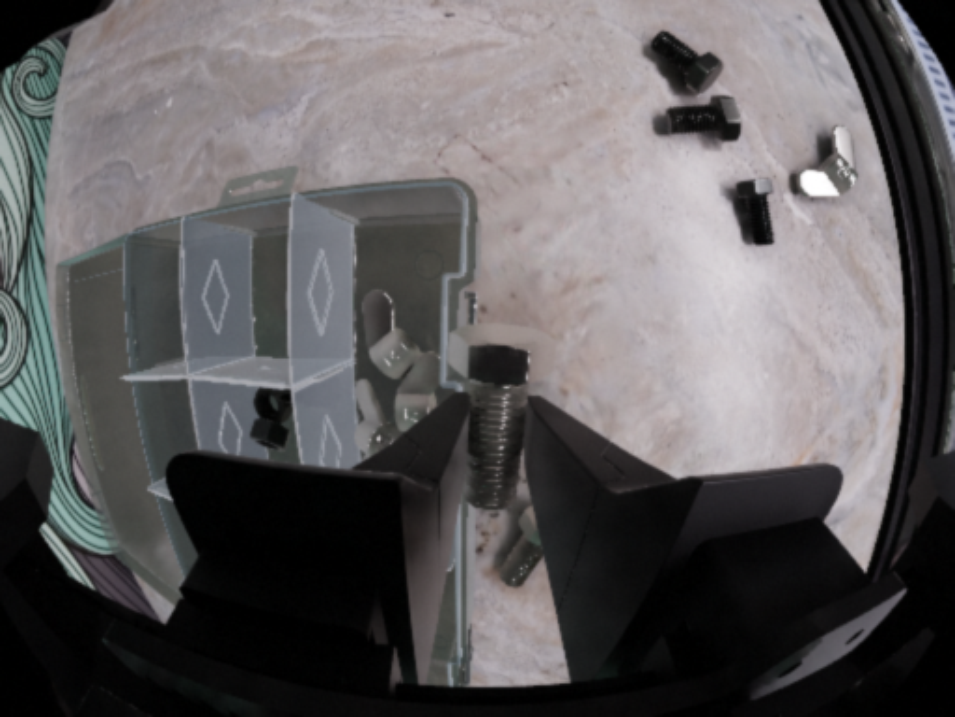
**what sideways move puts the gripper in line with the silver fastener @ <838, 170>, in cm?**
right: 17.8 centimeters

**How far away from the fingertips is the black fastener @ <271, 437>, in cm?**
about 14.0 centimeters

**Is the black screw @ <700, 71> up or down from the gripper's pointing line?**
up

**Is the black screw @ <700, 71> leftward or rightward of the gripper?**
right

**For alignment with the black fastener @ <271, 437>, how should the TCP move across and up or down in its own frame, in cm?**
left: 11.1 centimeters, down: 5.4 centimeters

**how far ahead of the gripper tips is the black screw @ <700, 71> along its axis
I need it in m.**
about 0.072 meters

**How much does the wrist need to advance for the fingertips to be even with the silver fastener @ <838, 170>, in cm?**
about 5.5 centimeters

